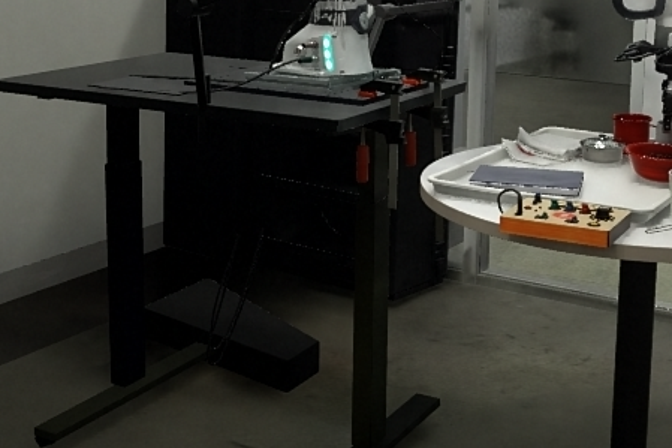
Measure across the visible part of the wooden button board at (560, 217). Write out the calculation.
Physical span ≈ 21.0 cm
Opposite edges: (507, 210), (628, 228)
Span in the image = sqrt((628 - 507)^2 + (228 - 210)^2) = 122 px
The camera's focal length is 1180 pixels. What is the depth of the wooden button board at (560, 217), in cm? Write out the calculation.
Distance = focal length * physical span / span in the image = 1180 * 21.0 / 122 = 203.1 cm
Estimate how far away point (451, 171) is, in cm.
235.7
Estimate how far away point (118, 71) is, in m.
2.808
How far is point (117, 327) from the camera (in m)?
2.946
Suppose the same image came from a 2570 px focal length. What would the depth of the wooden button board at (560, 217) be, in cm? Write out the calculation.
Distance = focal length * physical span / span in the image = 2570 * 21.0 / 122 = 442.4 cm
